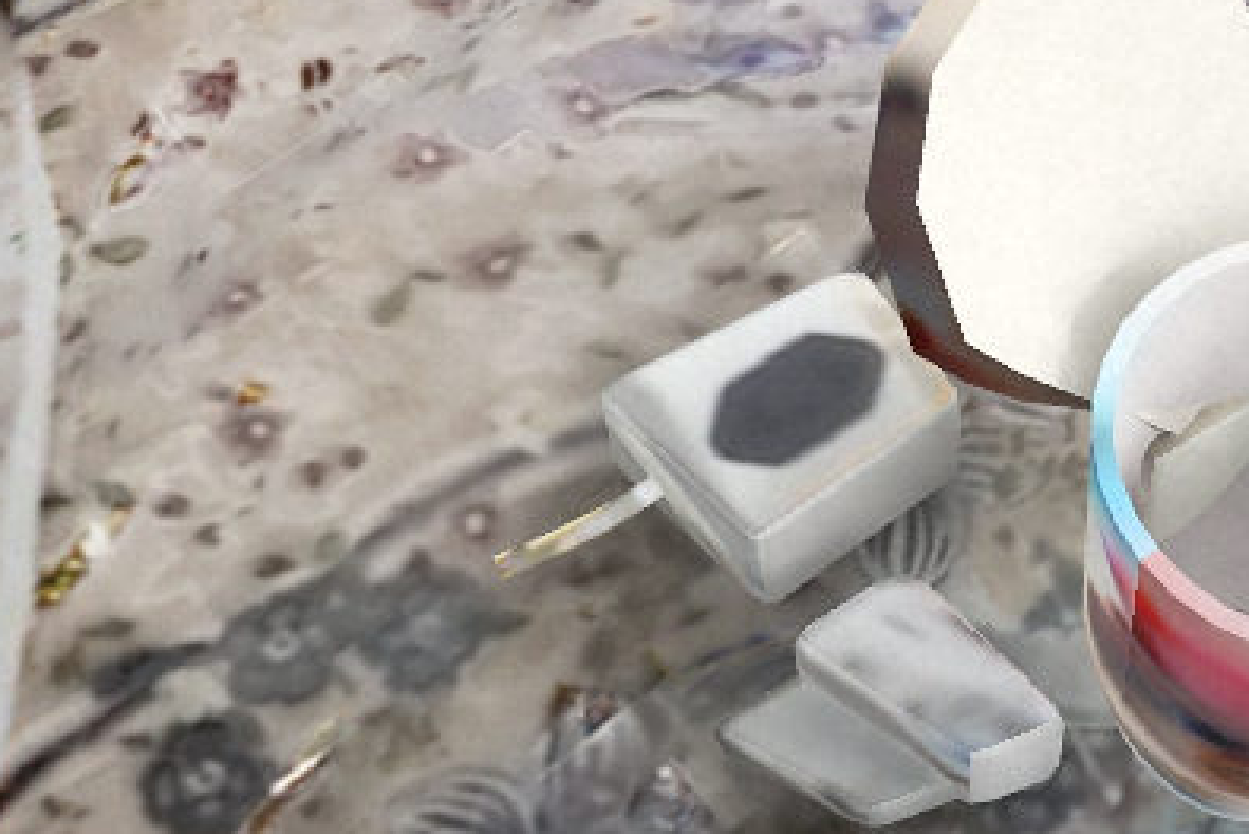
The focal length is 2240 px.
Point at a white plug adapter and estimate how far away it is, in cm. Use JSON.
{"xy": [863, 436], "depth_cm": 36.0}
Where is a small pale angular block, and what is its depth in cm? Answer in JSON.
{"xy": [857, 711], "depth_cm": 34.9}
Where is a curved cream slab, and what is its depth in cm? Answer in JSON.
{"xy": [993, 191], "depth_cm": 28.6}
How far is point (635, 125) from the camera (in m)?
0.435
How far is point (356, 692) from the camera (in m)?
0.372
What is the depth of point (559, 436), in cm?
39.7
